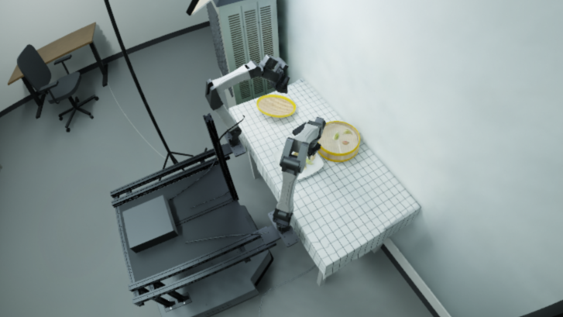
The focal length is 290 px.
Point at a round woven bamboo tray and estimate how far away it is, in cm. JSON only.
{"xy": [279, 108], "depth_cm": 191.7}
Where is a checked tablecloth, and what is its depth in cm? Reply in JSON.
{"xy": [355, 197], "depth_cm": 148.0}
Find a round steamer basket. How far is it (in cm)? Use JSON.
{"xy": [338, 159], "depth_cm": 161.9}
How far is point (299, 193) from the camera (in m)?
1.500
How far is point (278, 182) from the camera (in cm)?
154.5
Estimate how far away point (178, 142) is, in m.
2.727
